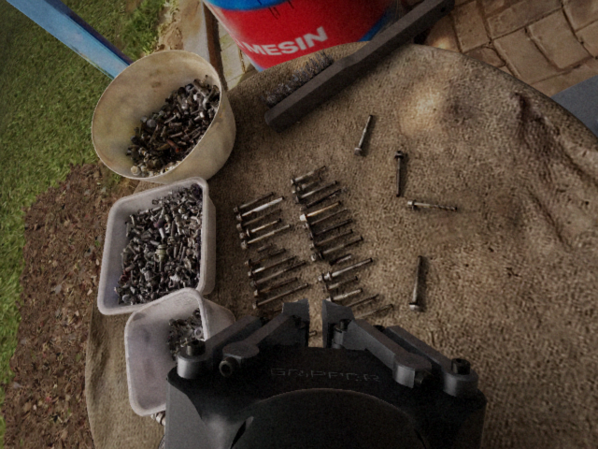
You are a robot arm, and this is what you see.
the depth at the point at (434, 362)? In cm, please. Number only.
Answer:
12.1
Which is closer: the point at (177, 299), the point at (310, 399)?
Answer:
point at (310, 399)
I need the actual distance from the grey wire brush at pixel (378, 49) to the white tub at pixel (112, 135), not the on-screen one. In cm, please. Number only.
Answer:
33.5
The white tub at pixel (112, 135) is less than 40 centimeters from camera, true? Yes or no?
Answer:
No.
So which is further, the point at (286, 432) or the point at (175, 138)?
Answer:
point at (175, 138)
